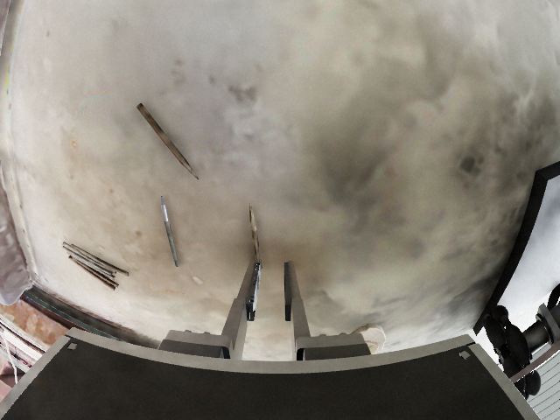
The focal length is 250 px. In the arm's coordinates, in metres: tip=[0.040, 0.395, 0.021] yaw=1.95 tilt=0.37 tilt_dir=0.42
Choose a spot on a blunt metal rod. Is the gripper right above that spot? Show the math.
Blunt metal rod: at (100, 260)
Going straight down, the gripper lands at: (271, 244)
Offset right in the image ≈ -0.181 m
Offset up in the image ≈ -0.026 m
Image right, in the arm's axes = (cos(yaw), sin(yaw)) = (cos(1.95), sin(1.95)) = (-0.370, 0.929)
Image up, in the arm's axes = (-sin(yaw), cos(yaw)) = (-0.929, -0.370)
Move = offset right × image right + offset up × image up = -0.181 × (-0.370, 0.929) + (-0.026) × (-0.929, -0.370) = (0.091, -0.159) m
Goal = tip + move = (0.040, 0.395) + (0.091, -0.159) = (0.131, 0.236) m
Distance to move = √(0.091² + (-0.159)²) = 0.183 m
Lined up (within 0.02 m)? 0.183 ≥ 0.02, so no
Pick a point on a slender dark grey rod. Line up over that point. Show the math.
Slender dark grey rod: at (176, 261)
Going straight down, the gripper lands at: (271, 244)
Offset right in the image ≈ -0.086 m
Offset up in the image ≈ -0.018 m
Image right, in the arm's axes = (cos(yaw), sin(yaw)) = (cos(1.95), sin(1.95)) = (-0.370, 0.929)
Image up, in the arm's axes = (-sin(yaw), cos(yaw)) = (-0.929, -0.370)
Move = offset right × image right + offset up × image up = -0.086 × (-0.370, 0.929) + (-0.018) × (-0.929, -0.370) = (0.049, -0.073) m
Goal = tip + move = (0.040, 0.395) + (0.049, -0.073) = (0.089, 0.322) m
Distance to move = √(0.049² + (-0.073)²) = 0.088 m
Lined up before the move (within 0.02 m)? 0.088 ≥ 0.02, so no
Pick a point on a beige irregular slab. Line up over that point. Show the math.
Beige irregular slab: at (374, 336)
Going straight down, the gripper lands at: (271, 244)
Offset right in the image ≈ 0.134 m
Offset up in the image ≈ -0.169 m
Image right, in the arm's axes = (cos(yaw), sin(yaw)) = (cos(1.95), sin(1.95)) = (-0.370, 0.929)
Image up, in the arm's axes = (-sin(yaw), cos(yaw)) = (-0.929, -0.370)
Move = offset right × image right + offset up × image up = 0.134 × (-0.370, 0.929) + (-0.169) × (-0.929, -0.370) = (0.107, 0.187) m
Goal = tip + move = (0.040, 0.395) + (0.107, 0.187) = (0.147, 0.582) m
Distance to move = √(0.107² + 0.187²) = 0.215 m
Lined up before the move (within 0.02 m)? 0.215 ≥ 0.02, so no
